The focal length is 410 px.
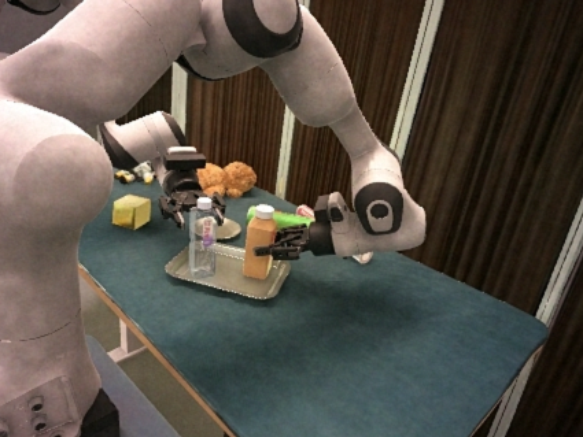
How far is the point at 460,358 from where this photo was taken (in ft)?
2.48

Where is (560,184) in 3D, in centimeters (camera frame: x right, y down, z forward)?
(61.0, -7.8, 96.7)

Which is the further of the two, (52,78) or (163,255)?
(163,255)

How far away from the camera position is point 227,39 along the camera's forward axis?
1.661ft

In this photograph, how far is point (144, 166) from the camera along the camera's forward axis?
133.5 cm

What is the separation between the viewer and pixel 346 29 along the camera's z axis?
1.19 meters

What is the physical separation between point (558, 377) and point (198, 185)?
1.01 metres

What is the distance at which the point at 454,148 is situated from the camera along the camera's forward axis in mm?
1045

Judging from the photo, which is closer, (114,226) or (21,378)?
(21,378)

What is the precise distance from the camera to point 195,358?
26.03 inches

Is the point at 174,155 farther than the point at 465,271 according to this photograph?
No

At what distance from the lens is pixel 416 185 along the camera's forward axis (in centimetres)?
111.4

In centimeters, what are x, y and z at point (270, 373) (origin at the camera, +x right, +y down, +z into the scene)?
(-3.3, 24.7, 65.5)

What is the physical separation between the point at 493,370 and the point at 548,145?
0.53 m

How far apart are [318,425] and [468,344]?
1.211 ft

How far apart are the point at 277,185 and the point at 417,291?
750 mm

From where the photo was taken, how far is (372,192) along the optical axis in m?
0.73
